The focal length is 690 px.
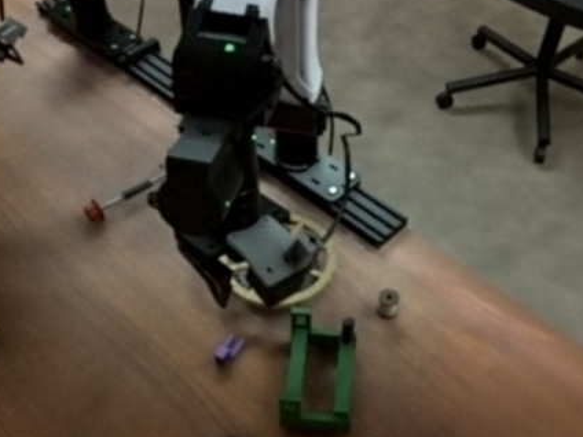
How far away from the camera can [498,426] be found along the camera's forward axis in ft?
2.527

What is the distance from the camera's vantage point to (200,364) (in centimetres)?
83.0

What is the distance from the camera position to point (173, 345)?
0.849m

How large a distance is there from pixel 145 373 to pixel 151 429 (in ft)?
0.248

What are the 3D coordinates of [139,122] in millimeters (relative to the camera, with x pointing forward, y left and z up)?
(1131, 243, 150)

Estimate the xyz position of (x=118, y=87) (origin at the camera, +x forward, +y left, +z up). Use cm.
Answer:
(119.2, 28.9, 21.7)

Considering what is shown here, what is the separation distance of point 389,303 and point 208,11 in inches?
16.79

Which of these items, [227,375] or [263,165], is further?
[263,165]

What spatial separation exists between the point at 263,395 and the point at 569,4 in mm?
1488

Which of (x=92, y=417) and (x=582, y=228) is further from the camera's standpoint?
(x=582, y=228)

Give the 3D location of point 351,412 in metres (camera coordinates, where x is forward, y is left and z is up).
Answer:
(0.784, -0.070, -0.228)

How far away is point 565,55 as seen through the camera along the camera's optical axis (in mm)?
2311

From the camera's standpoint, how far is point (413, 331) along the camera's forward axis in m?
0.859

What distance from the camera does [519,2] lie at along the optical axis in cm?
192.8

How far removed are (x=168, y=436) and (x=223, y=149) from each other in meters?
0.376

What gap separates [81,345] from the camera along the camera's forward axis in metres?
0.850

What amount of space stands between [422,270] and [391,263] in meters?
0.044

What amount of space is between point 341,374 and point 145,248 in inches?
13.50

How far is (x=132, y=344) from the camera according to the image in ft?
2.791

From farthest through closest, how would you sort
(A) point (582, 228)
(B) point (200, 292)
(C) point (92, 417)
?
(A) point (582, 228) → (B) point (200, 292) → (C) point (92, 417)

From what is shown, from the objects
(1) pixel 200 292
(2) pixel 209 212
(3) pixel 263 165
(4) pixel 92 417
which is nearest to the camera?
(2) pixel 209 212

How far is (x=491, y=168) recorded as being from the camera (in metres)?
2.117
